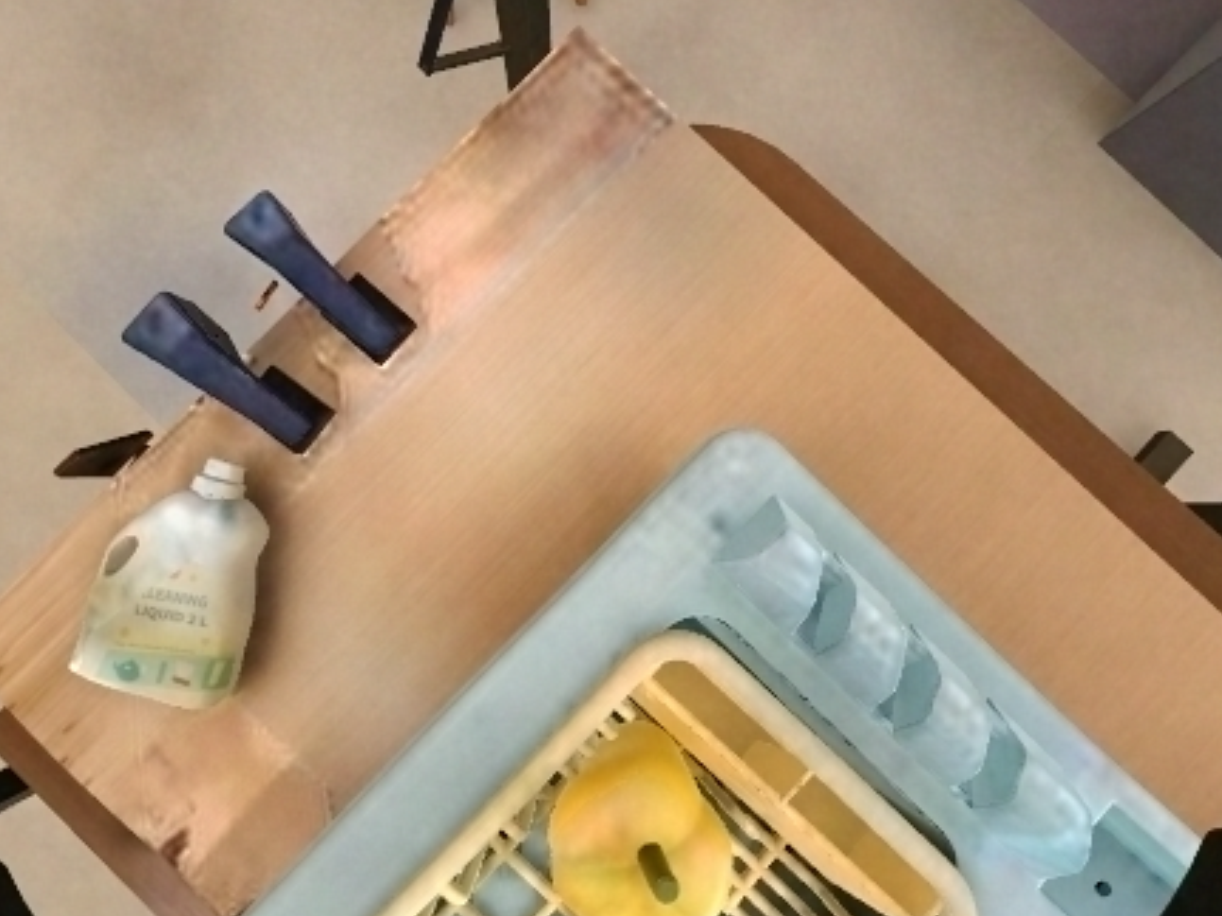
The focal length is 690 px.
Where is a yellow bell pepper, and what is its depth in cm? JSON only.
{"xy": [650, 877], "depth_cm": 17.0}
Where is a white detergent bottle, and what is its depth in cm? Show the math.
Position in the image: (165, 596)
Edges: (146, 697), (212, 456)
Apparent size = √((212 - 146)² + (697 - 456)²) = 250 px
True size ≈ 9.4 cm
Depth = focal length · true size / apparent size = 690 · 9.4 / 250 = 25.9 cm
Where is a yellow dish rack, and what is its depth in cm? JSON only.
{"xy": [834, 809], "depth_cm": 24.0}
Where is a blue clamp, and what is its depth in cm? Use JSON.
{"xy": [191, 333], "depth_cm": 25.4}
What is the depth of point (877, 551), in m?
0.21
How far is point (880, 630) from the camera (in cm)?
19.3
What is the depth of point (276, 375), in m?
0.29
